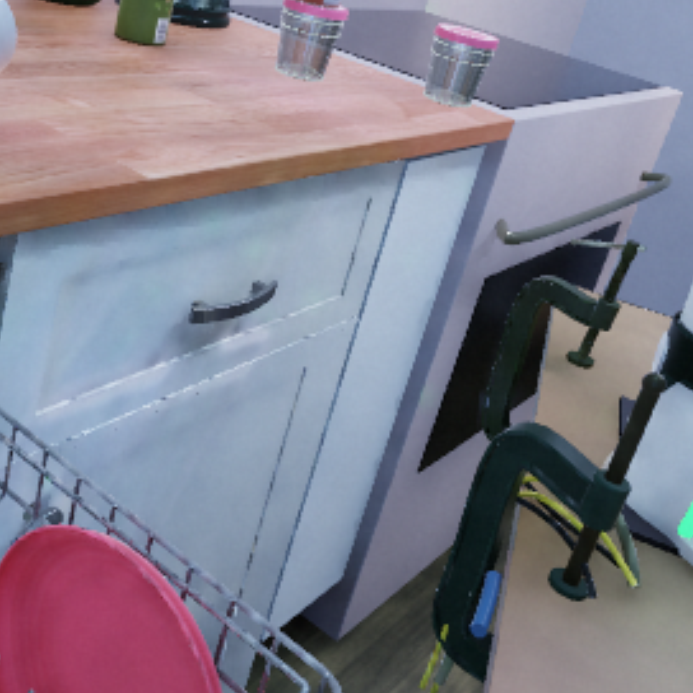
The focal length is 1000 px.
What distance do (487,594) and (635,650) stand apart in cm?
8.8

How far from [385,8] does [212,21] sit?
73.8 centimetres

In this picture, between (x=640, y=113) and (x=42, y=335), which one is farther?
(x=640, y=113)

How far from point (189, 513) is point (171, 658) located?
1.847 feet

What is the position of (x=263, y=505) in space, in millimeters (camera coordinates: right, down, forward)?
(-109, 201, 1300)

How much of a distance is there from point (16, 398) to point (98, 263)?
0.13m

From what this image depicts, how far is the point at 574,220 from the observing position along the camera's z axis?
60.93 inches

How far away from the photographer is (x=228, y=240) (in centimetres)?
94.2

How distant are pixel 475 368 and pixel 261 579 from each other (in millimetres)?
499

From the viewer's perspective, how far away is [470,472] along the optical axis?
1.92 m

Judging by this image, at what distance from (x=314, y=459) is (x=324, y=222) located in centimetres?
39.7

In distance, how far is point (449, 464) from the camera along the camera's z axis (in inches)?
70.58

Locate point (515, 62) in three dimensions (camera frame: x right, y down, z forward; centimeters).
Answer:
(29.3, -50.0, 177.6)

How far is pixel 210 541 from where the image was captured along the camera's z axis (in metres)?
1.21

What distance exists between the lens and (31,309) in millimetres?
745

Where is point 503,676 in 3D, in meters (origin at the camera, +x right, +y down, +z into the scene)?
(0.083, 0.181, 0.596)

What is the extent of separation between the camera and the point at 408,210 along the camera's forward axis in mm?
1243

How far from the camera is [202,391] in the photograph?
102.2 cm

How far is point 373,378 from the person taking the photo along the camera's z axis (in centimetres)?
139.8
